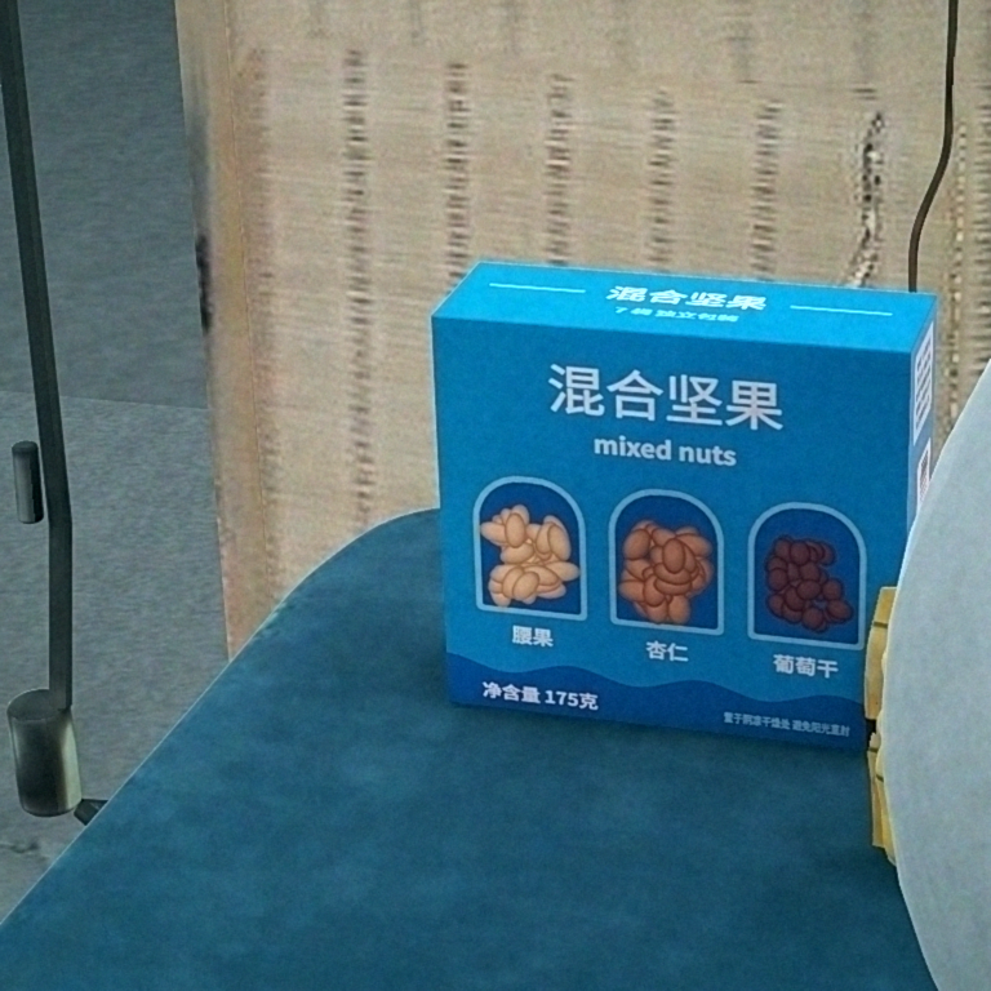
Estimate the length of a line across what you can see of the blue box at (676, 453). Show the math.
Physical span ≈ 14.9 cm
Opposite edges: (657, 726), (690, 276)
Span in pixels = √((690 - 657)² + (726 - 276)²) = 451 px
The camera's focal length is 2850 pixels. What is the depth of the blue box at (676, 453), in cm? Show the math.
Depth = focal length · physical span / span in pixels = 2850 · 14.9 / 451 = 94.2 cm
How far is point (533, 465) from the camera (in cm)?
91.9
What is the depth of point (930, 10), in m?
1.480
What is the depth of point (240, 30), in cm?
154.6
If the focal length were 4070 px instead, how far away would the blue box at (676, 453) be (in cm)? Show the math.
Depth = focal length · physical span / span in pixels = 4070 · 14.9 / 451 = 134.5 cm
